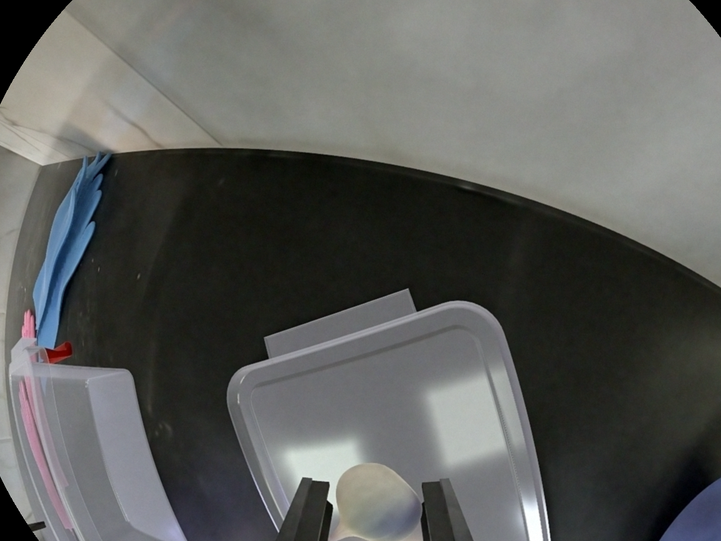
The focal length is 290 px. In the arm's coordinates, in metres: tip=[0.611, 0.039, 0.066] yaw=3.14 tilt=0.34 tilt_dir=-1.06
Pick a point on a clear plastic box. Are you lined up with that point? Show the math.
Clear plastic box: pixel (108, 445)
Going straight down, the gripper lands at: (381, 480)
Offset right in the image ≈ -0.181 m
Offset up in the image ≈ -0.013 m (as if seen from straight overhead; perspective puts the point's pixel above the landing spot)
Image right, in the arm's axes = (cos(yaw), sin(yaw)) = (cos(3.14), sin(3.14)) = (-1.000, 0.002)
Image up, in the arm's axes = (-sin(yaw), cos(yaw)) = (-0.002, -1.000)
Move = offset right · image right + offset up · image up = -0.181 · (-1.000, 0.002) + (-0.013) · (-0.002, -1.000) = (0.181, 0.013) m
Goal = tip + move = (0.611, 0.039) + (0.181, 0.013) = (0.792, 0.052) m
Length of the move = √(0.181² + 0.013²) = 0.181 m
Lined up (within 0.02 m)? 0.181 ≥ 0.02, so no
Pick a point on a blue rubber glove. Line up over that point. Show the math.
Blue rubber glove: pixel (65, 209)
Going straight down, the gripper lands at: (381, 480)
Offset right in the image ≈ -0.397 m
Offset up in the image ≈ 0.202 m
Image right, in the arm's axes = (cos(yaw), sin(yaw)) = (cos(3.14), sin(3.14)) = (-1.000, 0.002)
Image up, in the arm's axes = (-sin(yaw), cos(yaw)) = (-0.002, -1.000)
Move = offset right · image right + offset up · image up = -0.397 · (-1.000, 0.002) + 0.202 · (-0.002, -1.000) = (0.397, -0.203) m
Goal = tip + move = (0.611, 0.039) + (0.397, -0.203) = (1.008, -0.164) m
Length of the move = √(0.397² + (-0.203)²) = 0.446 m
Lined up before the move (within 0.02 m)? 0.446 ≥ 0.02, so no
